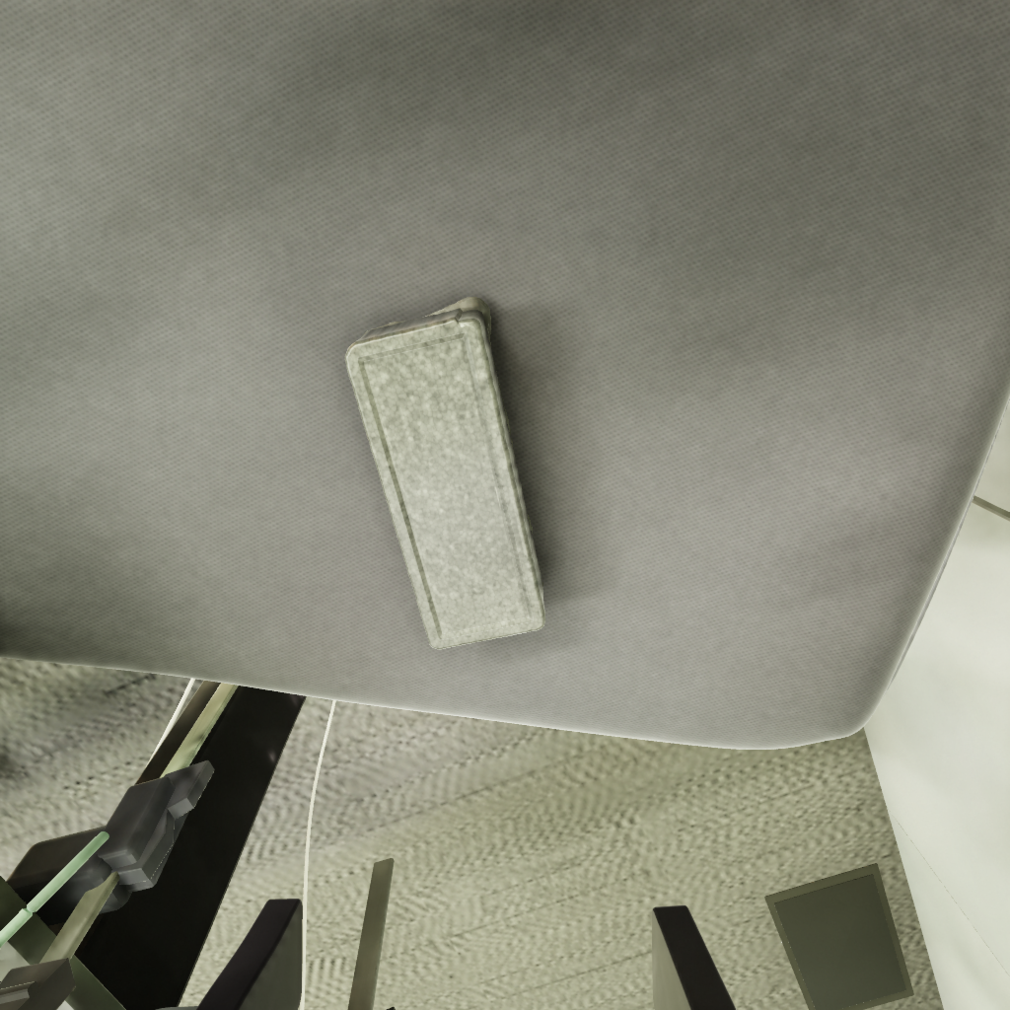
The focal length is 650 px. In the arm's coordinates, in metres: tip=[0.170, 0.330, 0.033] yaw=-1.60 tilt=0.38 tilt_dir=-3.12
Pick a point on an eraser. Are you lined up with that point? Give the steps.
Eraser: pixel (407, 408)
Where the gripper would land: (483, 621)
Gap right in the image ≈ -0.026 m
Gap up in the image ≈ 0.087 m
Image right, in the arm's axes = (cos(yaw), sin(yaw)) = (cos(-1.60), sin(-1.60)) = (-0.029, -1.000)
Image up, in the arm's axes = (-sin(yaw), cos(yaw)) = (1.000, -0.029)
Move = gap right × image right + gap up × image up = -0.026 × (-0.029, -1.000) + 0.087 × (1.000, -0.029) = (0.088, 0.023) m
Target = tip + move = (0.170, 0.330) + (0.088, 0.023) = (0.258, 0.353) m
Distance to move = √(0.088² + 0.023²) = 0.091 m
Lined up (within 0.02 m)? 0.091 ≥ 0.02, so no
